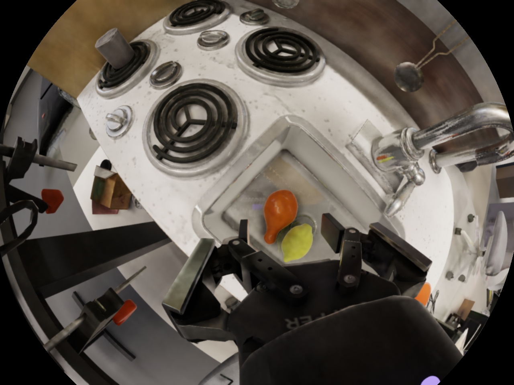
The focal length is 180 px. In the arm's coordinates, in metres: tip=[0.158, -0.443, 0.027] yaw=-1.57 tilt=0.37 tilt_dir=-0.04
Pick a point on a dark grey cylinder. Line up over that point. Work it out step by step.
Dark grey cylinder: at (117, 53)
Going straight down, the gripper lands at: (275, 217)
Offset right in the image ≈ -0.220 m
Offset up in the image ≈ 0.245 m
Image right, in the arm's axes = (cos(yaw), sin(yaw)) = (cos(-1.57), sin(-1.57)) = (0.001, -1.000)
Image up, in the arm's axes = (-sin(yaw), cos(yaw)) = (1.000, 0.001)
Move = offset right × image right + offset up × image up = -0.220 × (0.001, -1.000) + 0.245 × (1.000, 0.001) = (0.245, 0.220) m
Goal = tip + move = (0.158, -0.443) + (0.245, 0.220) = (0.403, -0.223) m
Distance to move = √(0.245² + 0.220²) = 0.329 m
Lined up to begin with (within 0.02 m)? 0.329 ≥ 0.02, so no
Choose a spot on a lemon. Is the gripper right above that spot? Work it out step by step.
Lemon: at (299, 243)
Going straight down, the gripper lands at: (275, 217)
Offset right in the image ≈ 0.029 m
Offset up in the image ≈ -0.036 m
Image right, in the arm's axes = (cos(yaw), sin(yaw)) = (cos(-1.57), sin(-1.57)) = (0.001, -1.000)
Image up, in the arm's axes = (-sin(yaw), cos(yaw)) = (1.000, 0.001)
Move = offset right × image right + offset up × image up = 0.029 × (0.001, -1.000) + (-0.036) × (1.000, 0.001) = (-0.036, -0.029) m
Goal = tip + move = (0.158, -0.443) + (-0.036, -0.029) = (0.122, -0.472) m
Distance to move = √((-0.036)² + (-0.029)²) = 0.046 m
Lined up (within 0.02 m)? 0.046 ≥ 0.02, so no
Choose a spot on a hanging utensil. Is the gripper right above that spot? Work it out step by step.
Hanging utensil: at (403, 73)
Going straight down, the gripper lands at: (275, 217)
Offset right in the image ≈ 0.157 m
Offset up in the image ≈ 0.158 m
Image right, in the arm's axes = (cos(yaw), sin(yaw)) = (cos(-1.57), sin(-1.57)) = (0.001, -1.000)
Image up, in the arm's axes = (-sin(yaw), cos(yaw)) = (1.000, 0.001)
Move = offset right × image right + offset up × image up = 0.157 × (0.001, -1.000) + 0.158 × (1.000, 0.001) = (0.158, -0.157) m
Goal = tip + move = (0.158, -0.443) + (0.158, -0.157) = (0.316, -0.600) m
Distance to move = √(0.158² + (-0.157)²) = 0.223 m
Lined up (within 0.02 m)? 0.223 ≥ 0.02, so no
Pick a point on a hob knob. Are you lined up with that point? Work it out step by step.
Hob knob: at (166, 72)
Going straight down, the gripper lands at: (275, 217)
Offset right in the image ≈ -0.139 m
Offset up in the image ≈ 0.203 m
Image right, in the arm's axes = (cos(yaw), sin(yaw)) = (cos(-1.57), sin(-1.57)) = (0.001, -1.000)
Image up, in the arm's axes = (-sin(yaw), cos(yaw)) = (1.000, 0.001)
Move = offset right × image right + offset up × image up = -0.139 × (0.001, -1.000) + 0.203 × (1.000, 0.001) = (0.203, 0.139) m
Goal = tip + move = (0.158, -0.443) + (0.203, 0.139) = (0.361, -0.304) m
Distance to move = √(0.203² + 0.139²) = 0.246 m
Lined up (within 0.02 m)? 0.246 ≥ 0.02, so no
